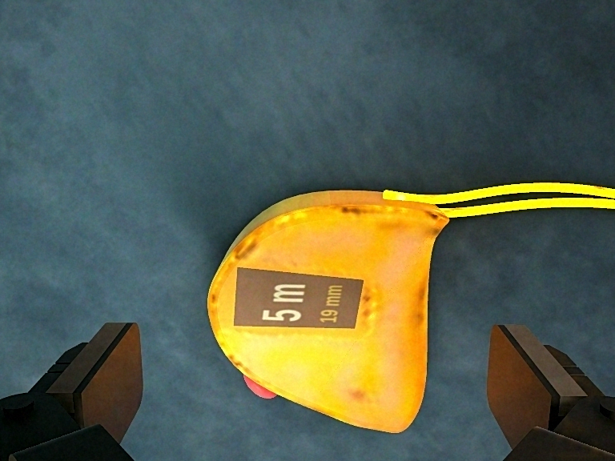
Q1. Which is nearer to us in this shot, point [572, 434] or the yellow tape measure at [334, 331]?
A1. point [572, 434]

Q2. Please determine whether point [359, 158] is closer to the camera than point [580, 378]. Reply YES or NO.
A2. NO

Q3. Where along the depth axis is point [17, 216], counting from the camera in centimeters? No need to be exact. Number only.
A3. 21

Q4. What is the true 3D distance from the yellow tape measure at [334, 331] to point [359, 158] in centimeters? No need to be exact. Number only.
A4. 6

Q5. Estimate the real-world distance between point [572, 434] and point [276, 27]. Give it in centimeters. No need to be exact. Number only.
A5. 15

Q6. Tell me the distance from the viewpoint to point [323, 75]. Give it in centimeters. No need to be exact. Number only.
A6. 20

